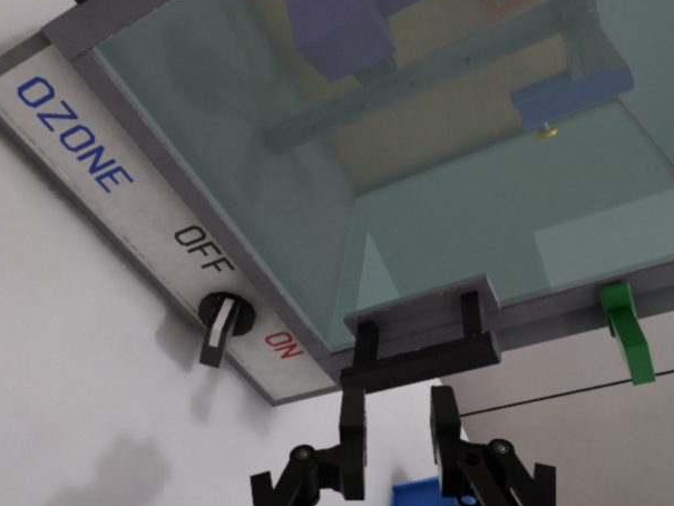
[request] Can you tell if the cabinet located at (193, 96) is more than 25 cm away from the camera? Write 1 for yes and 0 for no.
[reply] 0
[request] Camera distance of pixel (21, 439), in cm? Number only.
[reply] 17.9
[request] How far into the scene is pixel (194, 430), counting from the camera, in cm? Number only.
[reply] 24.6
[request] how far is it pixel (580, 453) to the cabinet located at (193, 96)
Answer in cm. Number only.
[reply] 67.9
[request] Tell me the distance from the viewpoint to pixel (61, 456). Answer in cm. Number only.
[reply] 18.9
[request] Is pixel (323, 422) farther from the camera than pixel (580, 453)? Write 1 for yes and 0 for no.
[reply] 0
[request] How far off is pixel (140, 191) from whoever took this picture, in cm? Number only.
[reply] 21.6
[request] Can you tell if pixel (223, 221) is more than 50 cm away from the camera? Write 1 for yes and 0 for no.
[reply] 0
